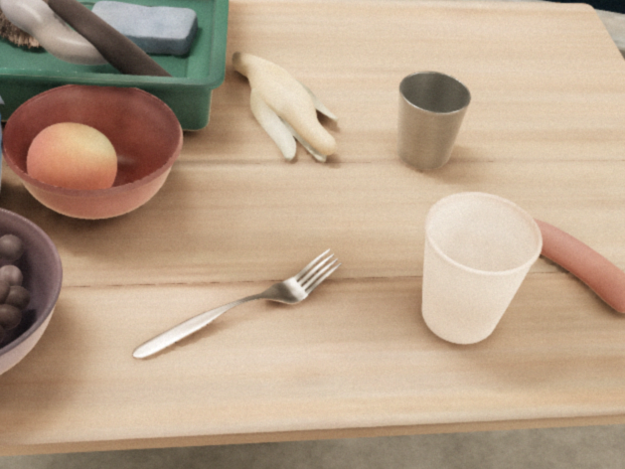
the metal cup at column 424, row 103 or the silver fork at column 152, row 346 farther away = the metal cup
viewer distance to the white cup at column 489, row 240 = 76.3 centimetres
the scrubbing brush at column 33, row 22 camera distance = 95.5 centimetres
